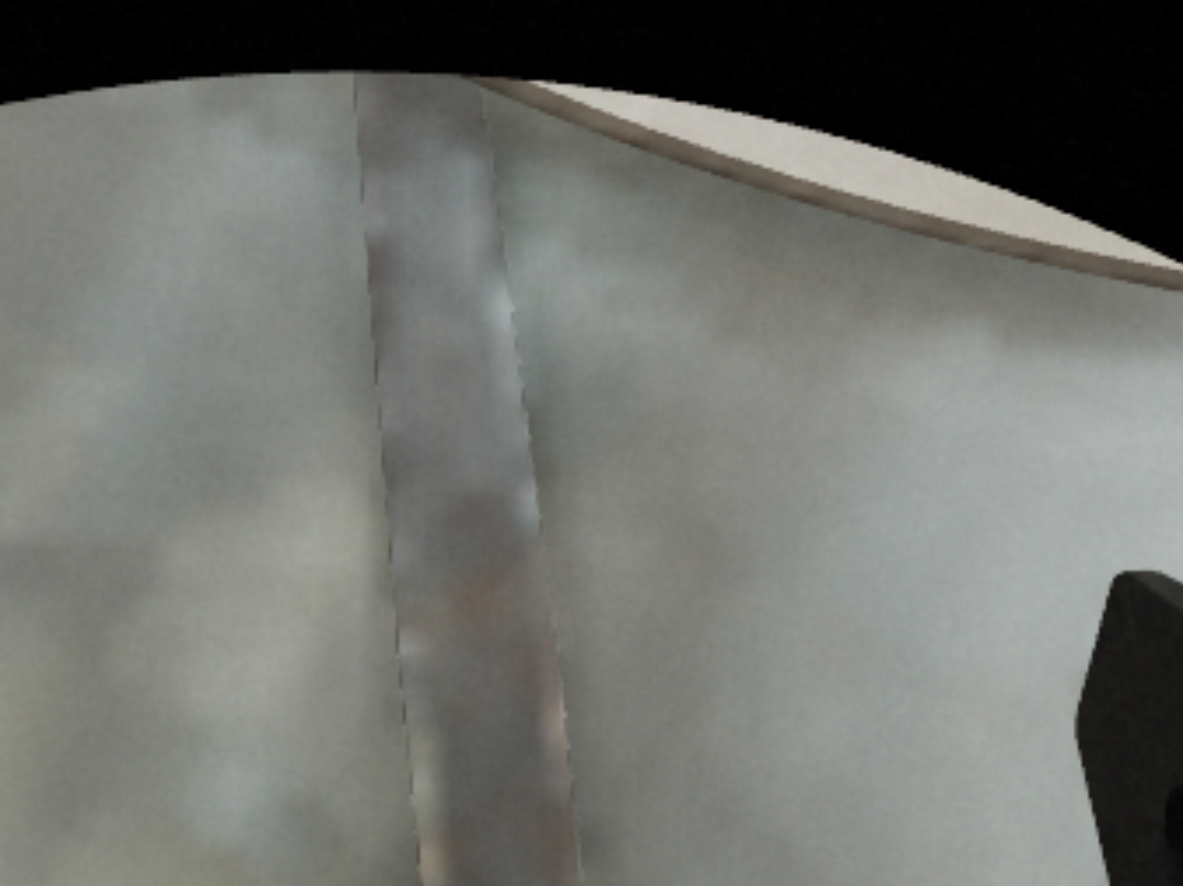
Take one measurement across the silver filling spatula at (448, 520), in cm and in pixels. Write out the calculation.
True span ≈ 1.5 cm
Endpoints: (388, 527), (538, 510)
Apparent span = √((538 - 388)² + (527 - 510)²) = 151 px
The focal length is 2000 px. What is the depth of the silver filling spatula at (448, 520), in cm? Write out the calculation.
Distance from the camera = focal length · true span / apparent span = 2000 · 1.5 / 151 = 19.9 cm
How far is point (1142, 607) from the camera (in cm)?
12.6
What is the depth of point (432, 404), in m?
0.196
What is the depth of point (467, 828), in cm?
20.2
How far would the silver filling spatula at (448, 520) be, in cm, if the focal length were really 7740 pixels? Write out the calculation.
Distance from the camera = focal length · true span / apparent span = 7740 · 1.5 / 151 = 76.9 cm
